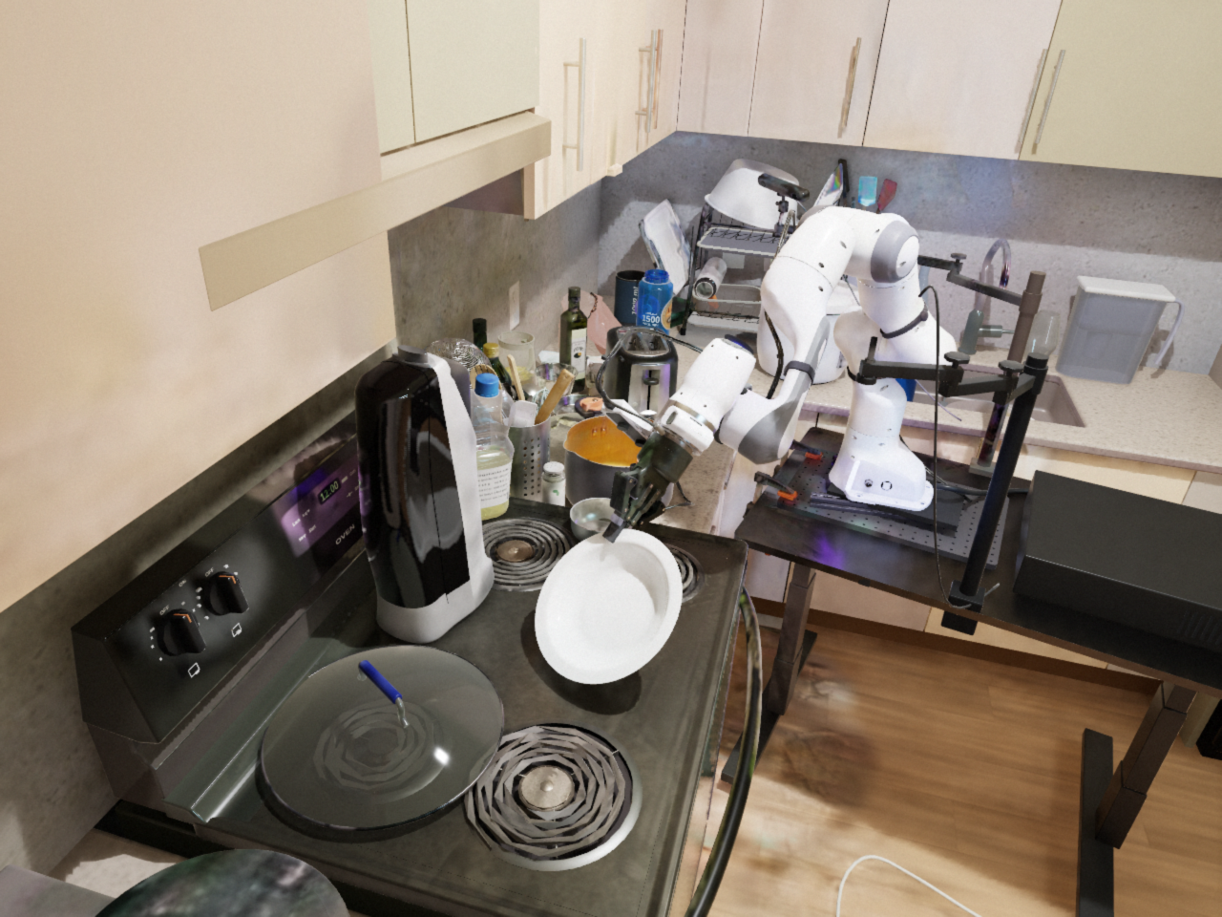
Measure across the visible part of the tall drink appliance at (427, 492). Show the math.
Actual span ~ 17.4 cm
Opposite edges: (360, 500), (478, 486)
Span in pixels = sqrt((478 - 360)**2 + (500 - 486)**2) = 119 px
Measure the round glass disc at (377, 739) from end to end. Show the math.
Actual span ~ 30.0 cm
Opposite edges: (264, 777), (501, 698)
Span in pixels = sqrt((501 - 264)**2 + (777 - 698)**2) = 250 px
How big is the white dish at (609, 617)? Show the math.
Actual span ~ 23.5 cm
Opposite edges: (549, 665), (667, 547)
Span in pixels = sqrt((667 - 549)**2 + (665 - 547)**2) = 167 px
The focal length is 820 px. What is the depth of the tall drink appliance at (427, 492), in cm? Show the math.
Depth = focal length * actual span / span in pixels = 820 * 17.4 / 119 = 119.9 cm
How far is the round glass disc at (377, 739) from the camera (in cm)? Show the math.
Depth = focal length * actual span / span in pixels = 820 * 30.0 / 250 = 98.4 cm
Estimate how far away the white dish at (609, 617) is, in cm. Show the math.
Depth = focal length * actual span / span in pixels = 820 * 23.5 / 167 = 115.4 cm
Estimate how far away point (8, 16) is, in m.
0.421
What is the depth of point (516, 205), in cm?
132.7
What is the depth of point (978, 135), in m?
2.064
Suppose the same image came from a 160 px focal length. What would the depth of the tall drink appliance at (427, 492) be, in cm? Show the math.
Depth = focal length * actual span / span in pixels = 160 * 17.4 / 119 = 23.4 cm
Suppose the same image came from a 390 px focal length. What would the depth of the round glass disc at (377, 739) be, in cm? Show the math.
Depth = focal length * actual span / span in pixels = 390 * 30.0 / 250 = 46.8 cm
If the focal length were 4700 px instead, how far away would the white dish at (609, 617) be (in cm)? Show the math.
Depth = focal length * actual span / span in pixels = 4700 * 23.5 / 167 = 661.4 cm
